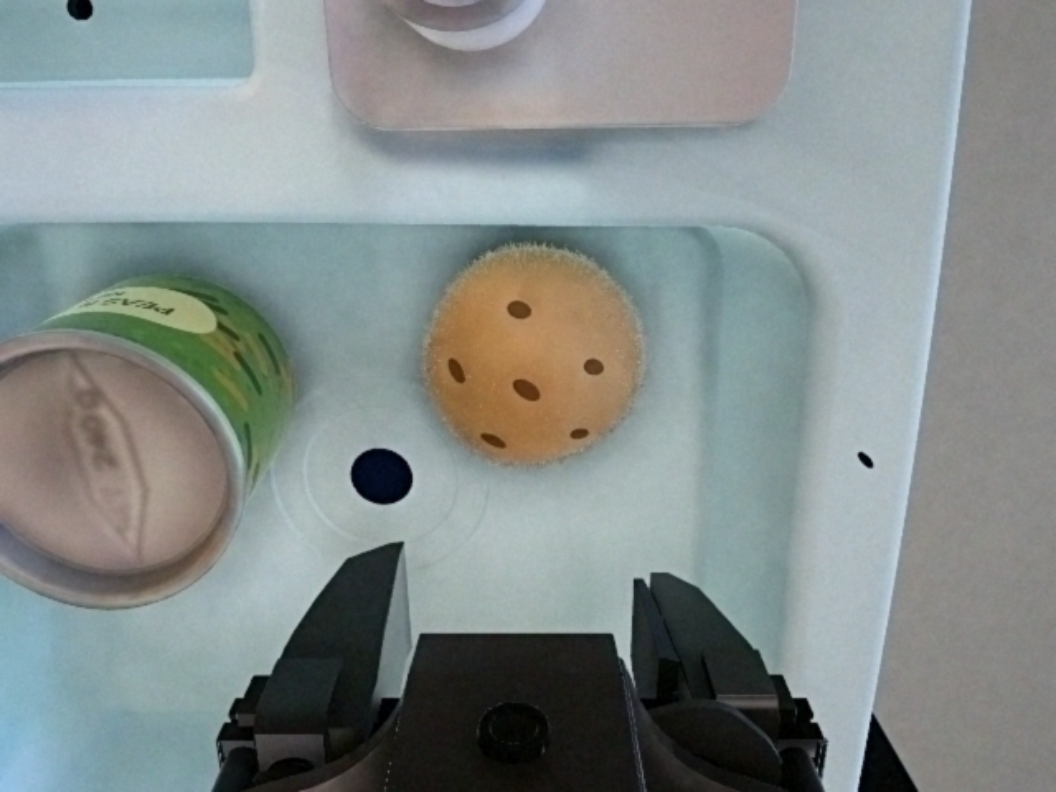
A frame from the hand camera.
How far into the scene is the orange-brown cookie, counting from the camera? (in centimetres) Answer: 20.9 centimeters
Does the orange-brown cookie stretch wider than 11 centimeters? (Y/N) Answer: N
